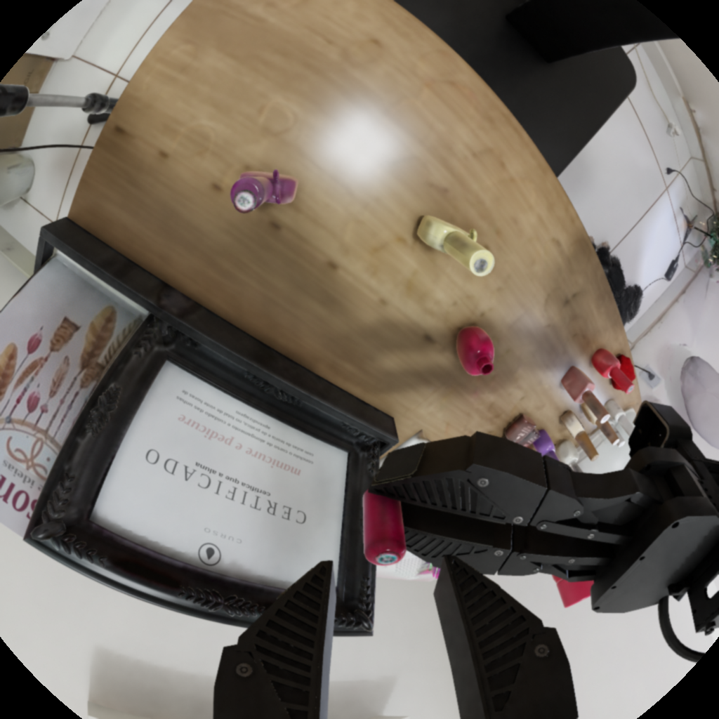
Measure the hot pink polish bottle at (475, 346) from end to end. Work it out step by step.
Actual span ≈ 4.4 cm
Edges: (475, 326), (475, 375)
Apparent span = 375 - 326 = 49 px
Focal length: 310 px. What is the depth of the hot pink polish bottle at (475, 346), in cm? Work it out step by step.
Distance = focal length * actual span / apparent span = 310 * 4.4 / 49 = 27.8 cm
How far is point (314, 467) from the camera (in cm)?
25.9
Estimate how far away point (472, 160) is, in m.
0.19
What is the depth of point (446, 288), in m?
0.26
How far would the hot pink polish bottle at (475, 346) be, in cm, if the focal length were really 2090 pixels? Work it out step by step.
Distance = focal length * actual span / apparent span = 2090 * 4.4 / 49 = 187.7 cm
